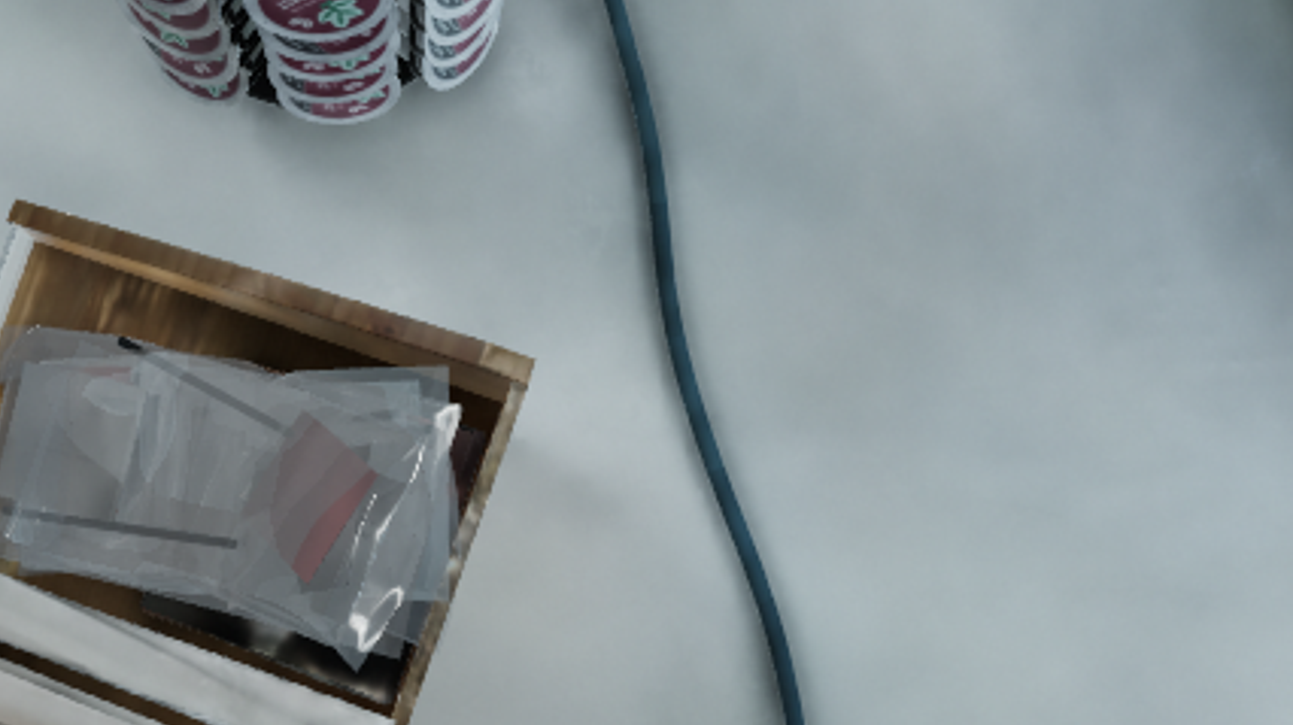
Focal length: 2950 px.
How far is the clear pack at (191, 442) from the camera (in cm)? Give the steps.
True span ≈ 7.6 cm
Edges: (161, 593), (209, 355)
Span in the image = √((209 - 161)² + (593 - 355)²) = 243 px
Depth = focal length × true span / span in the image = 2950 × 7.6 / 243 = 92.3 cm
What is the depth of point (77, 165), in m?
1.281
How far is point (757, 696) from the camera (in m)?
1.290
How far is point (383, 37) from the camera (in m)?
1.059
